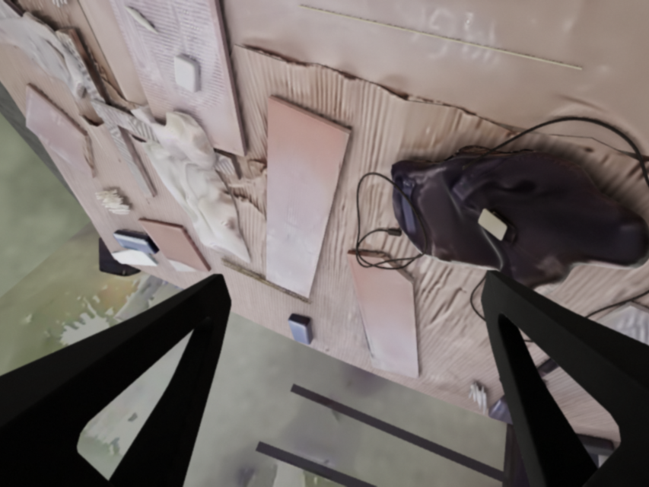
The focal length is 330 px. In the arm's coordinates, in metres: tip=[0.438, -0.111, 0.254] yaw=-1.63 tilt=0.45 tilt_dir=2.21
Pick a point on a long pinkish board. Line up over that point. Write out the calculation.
Long pinkish board: at (303, 180)
Where the gripper would land: (476, 6)
Offset right in the picture ≈ -0.198 m
Offset up in the picture ≈ -0.232 m
Picture right, in the arm's axes = (cos(yaw), sin(yaw)) = (cos(-1.63), sin(-1.63)) = (-0.059, -0.998)
Picture up, in the arm's axes = (-sin(yaw), cos(yaw)) = (0.998, -0.059)
Move = offset right × picture right + offset up × picture up = -0.198 × (-0.059, -0.998) + (-0.232) × (0.998, -0.059) = (-0.220, 0.211) m
New position = tip + move = (0.438, -0.111) + (-0.220, 0.211) = (0.218, 0.100) m
Distance to move = √((-0.220)² + 0.211²) = 0.305 m
Lined up before moving (within 0.02 m)? 0.305 ≥ 0.02, so no
